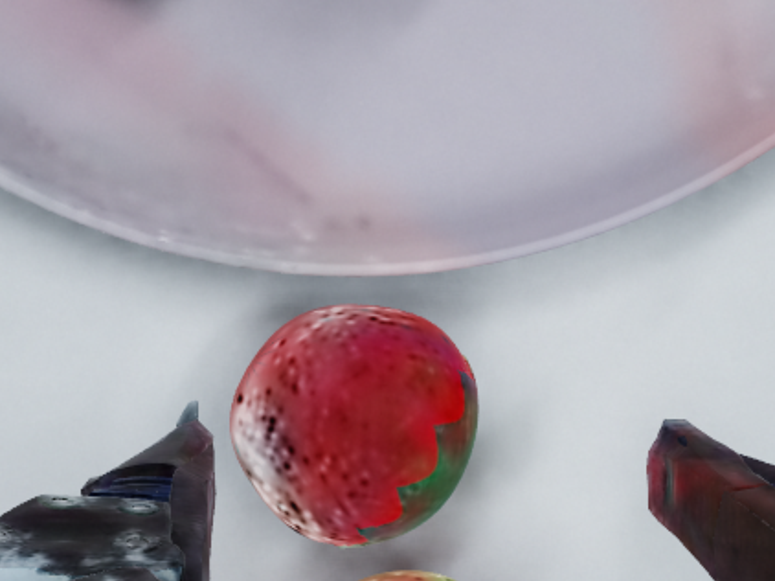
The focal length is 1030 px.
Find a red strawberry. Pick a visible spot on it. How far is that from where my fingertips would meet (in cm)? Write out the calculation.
Where the fingertips would meet: pixel (423, 439), depth ≈ 19.9 cm
Red strawberry: pixel (335, 381), depth ≈ 18.1 cm
Forward = object depth - fingertip depth = 18.1 - 19.9 = -1.8 cm
Right of the fingertips ≈ -1.8 cm
Down from the fingertips ≈ -1.2 cm
Straight-line distance = sqrt(forward^2 + right^2 + down^2) = sqrt((-1.8)^2 + (-1.8)^2 + (-1.2)^2) = 2.8 cm
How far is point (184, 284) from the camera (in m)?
0.21
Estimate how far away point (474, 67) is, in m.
0.20
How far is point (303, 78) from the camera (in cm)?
19.8
